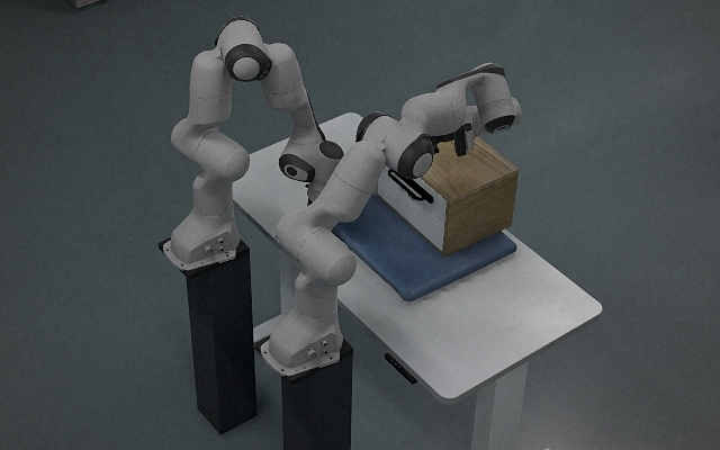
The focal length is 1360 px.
The Euclidean distance from the spot at (431, 408) to the blue cushion at (394, 235) measures 0.78 m.
Measured from the camera, the spot at (263, 164) is 4.24 m away.
The camera is separated from the blue cushion at (394, 235) by 3.93 m.
The spot at (431, 408) and the spot at (218, 215) differ in depth, and the closer of them is the spot at (218, 215).
